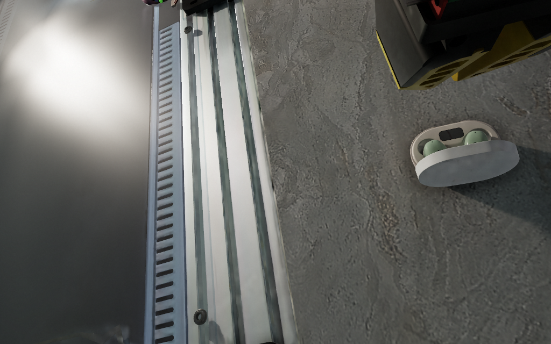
Query: In this image, is the white oval charging case at x=492, y=162 over 30 centimetres away from the camera? Return a boolean.
Result: false
Query: In this image, is the spot at pixel x=471, y=142 over 50 centimetres away from the camera? Return a boolean.
Result: false
Query: In this image, is the spot at pixel x=278, y=155 over 50 centimetres away from the camera? Return a boolean.
Result: false
Query: In this image, is the spot at pixel x=458, y=322 over 50 centimetres away from the camera? Return a boolean.
Result: false
Query: In this image, is the spot at pixel x=207, y=15 over 30 centimetres away from the camera? Return a boolean.
Result: true
